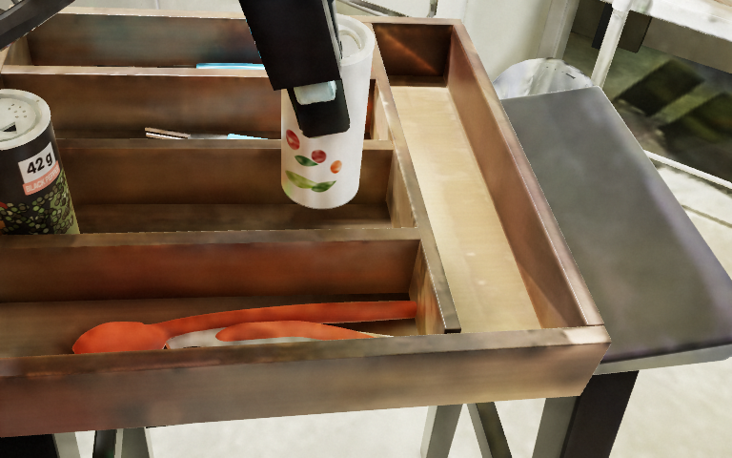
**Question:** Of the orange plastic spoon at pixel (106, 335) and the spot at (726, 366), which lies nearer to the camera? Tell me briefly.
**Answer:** Pretty sure it's the orange plastic spoon at pixel (106, 335).

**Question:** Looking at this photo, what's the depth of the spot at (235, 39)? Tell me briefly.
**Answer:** Its depth is about 50.2 centimeters.

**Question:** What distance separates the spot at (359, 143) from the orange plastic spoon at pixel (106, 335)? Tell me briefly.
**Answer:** They're about 15.0 centimeters apart.

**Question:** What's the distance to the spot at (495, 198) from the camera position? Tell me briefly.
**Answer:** Maybe 45.0 centimeters.

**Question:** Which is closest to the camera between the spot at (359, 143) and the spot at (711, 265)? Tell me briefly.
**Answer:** Looks like the spot at (359, 143).

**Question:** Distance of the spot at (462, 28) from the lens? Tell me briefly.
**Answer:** Its depth is about 51.7 centimeters.

